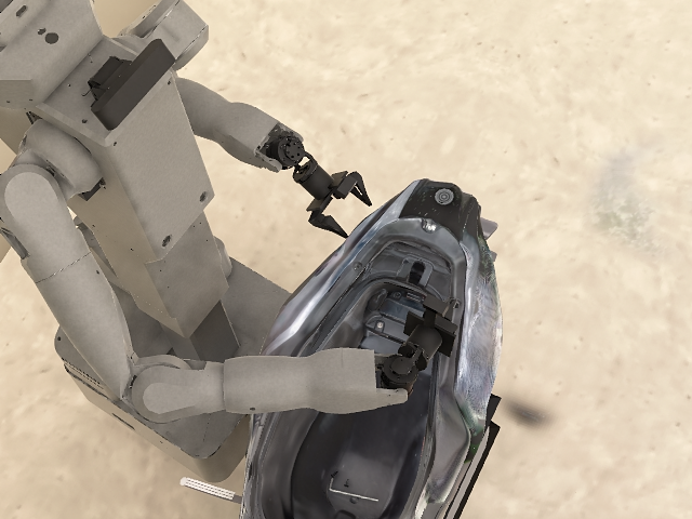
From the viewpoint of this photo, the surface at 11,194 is two hundred twenty-three centimetres away.
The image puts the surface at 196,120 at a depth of two hundred seventy-one centimetres.
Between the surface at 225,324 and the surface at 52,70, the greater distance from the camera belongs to the surface at 225,324.
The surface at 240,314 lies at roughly three hundred thirty-five centimetres from the camera.
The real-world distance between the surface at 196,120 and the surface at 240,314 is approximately seventy-eight centimetres.
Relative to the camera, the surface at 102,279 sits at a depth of two hundred thirty-one centimetres.
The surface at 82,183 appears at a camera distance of two hundred thirty centimetres.
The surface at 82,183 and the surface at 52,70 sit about twenty-one centimetres from each other.
